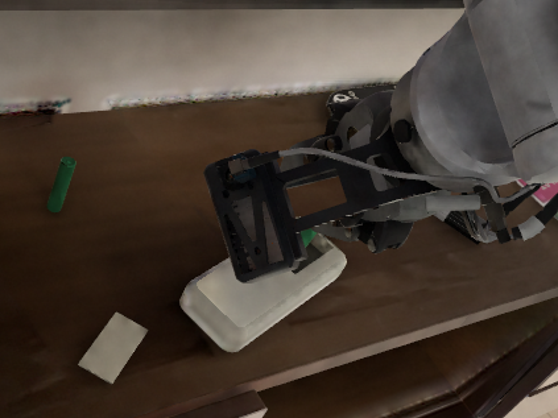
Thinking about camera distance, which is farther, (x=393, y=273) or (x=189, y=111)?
(x=189, y=111)

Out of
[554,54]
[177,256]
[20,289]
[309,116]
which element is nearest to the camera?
[554,54]

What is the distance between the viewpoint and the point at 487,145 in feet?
1.51

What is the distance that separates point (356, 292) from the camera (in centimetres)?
68.2

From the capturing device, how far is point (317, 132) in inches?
32.06

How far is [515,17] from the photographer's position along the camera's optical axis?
1.295ft

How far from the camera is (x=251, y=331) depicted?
587 mm

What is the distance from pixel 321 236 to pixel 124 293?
6.38 inches

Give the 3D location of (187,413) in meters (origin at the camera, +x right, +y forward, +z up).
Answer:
(-0.055, 0.548, -0.124)

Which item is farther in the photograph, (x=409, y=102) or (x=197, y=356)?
(x=197, y=356)

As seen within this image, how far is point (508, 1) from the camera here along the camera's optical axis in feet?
1.30

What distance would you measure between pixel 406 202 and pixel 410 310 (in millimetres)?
188

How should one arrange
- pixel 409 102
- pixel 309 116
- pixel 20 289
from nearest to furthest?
pixel 409 102 → pixel 20 289 → pixel 309 116

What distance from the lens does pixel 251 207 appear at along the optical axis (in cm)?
48.8

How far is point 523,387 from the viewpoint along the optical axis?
94.7 centimetres

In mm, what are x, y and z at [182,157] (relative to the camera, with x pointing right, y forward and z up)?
(-76, 715, 40)

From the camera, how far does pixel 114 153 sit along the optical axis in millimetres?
686

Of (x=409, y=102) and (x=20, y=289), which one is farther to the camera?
(x=20, y=289)

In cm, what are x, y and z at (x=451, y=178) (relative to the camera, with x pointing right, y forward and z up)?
(8.5, 45.6, 1.5)

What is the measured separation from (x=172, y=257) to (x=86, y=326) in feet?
0.31

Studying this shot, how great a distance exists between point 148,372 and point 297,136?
31.0cm

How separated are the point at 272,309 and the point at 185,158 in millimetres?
169

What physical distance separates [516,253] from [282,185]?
0.37 metres
